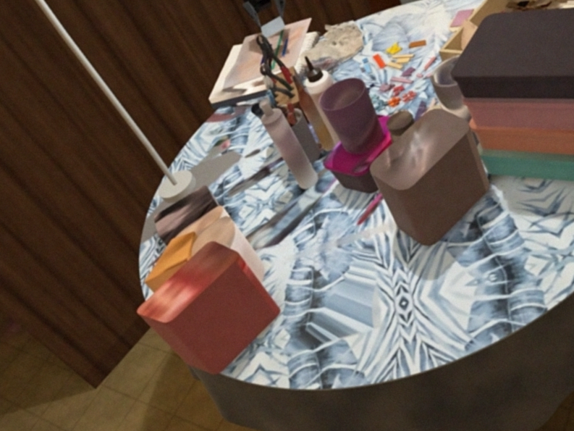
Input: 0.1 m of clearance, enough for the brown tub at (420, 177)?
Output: No
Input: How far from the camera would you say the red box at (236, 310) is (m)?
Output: Around 1.21 m
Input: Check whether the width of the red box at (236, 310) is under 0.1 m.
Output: No
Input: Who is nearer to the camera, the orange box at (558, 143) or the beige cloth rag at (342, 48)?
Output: The orange box
